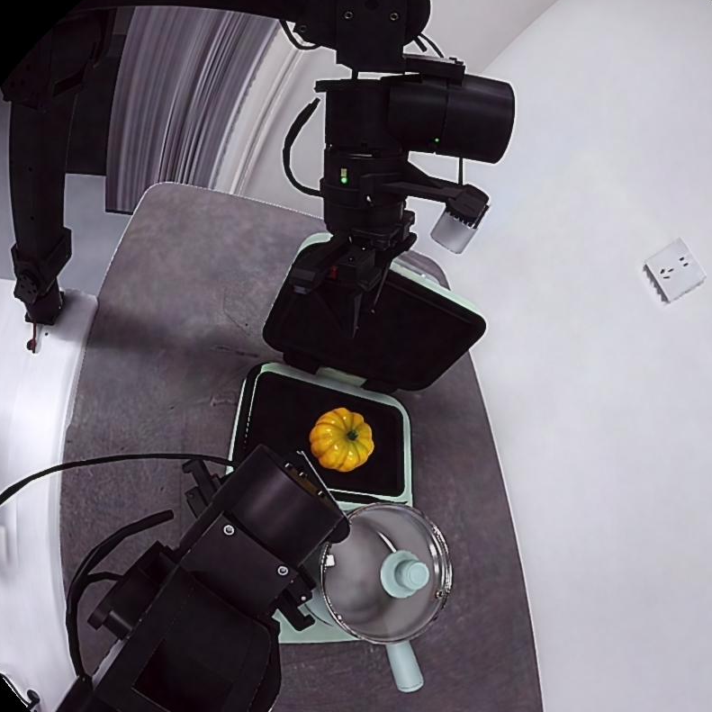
line length the spot at (635, 561) to the clear lid at (395, 591): 44.1 centimeters.
Euclidean distance the yellow pumpkin at (336, 435) to the spot at (431, 455): 25.6 centimeters.
distance from camera to the clear lid at (395, 591): 26.9 centimeters.
the yellow pumpkin at (336, 435) distance from lens: 39.8 centimeters.
the spot at (210, 549) camera distance: 12.5 centimeters.
line length the spot at (551, 49) to the spot at (170, 290): 115.2 centimeters.
